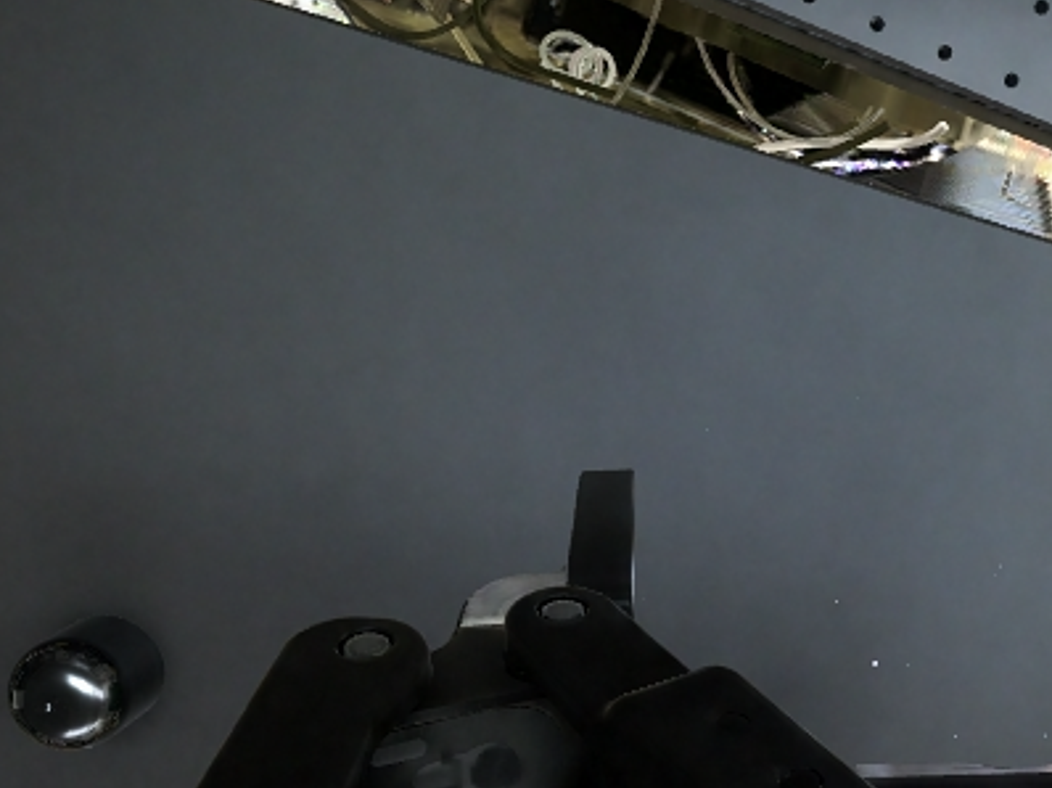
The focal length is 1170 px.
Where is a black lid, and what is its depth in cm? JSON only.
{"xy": [107, 662], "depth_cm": 51.4}
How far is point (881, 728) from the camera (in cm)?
56.5
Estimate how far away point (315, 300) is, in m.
0.520
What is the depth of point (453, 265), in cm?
51.7
